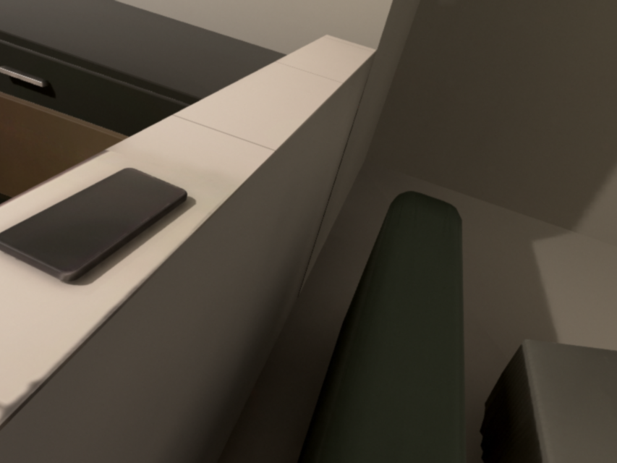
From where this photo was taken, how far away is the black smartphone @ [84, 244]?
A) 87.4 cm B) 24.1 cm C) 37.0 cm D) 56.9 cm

C)

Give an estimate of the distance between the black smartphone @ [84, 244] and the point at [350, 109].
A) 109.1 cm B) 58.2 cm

A)

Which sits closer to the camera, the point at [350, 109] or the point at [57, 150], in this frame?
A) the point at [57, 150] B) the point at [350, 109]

A)

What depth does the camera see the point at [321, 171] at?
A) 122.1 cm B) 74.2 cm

A)

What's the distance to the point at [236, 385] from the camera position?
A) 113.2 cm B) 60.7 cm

A)

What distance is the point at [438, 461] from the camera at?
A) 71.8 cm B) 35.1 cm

A)

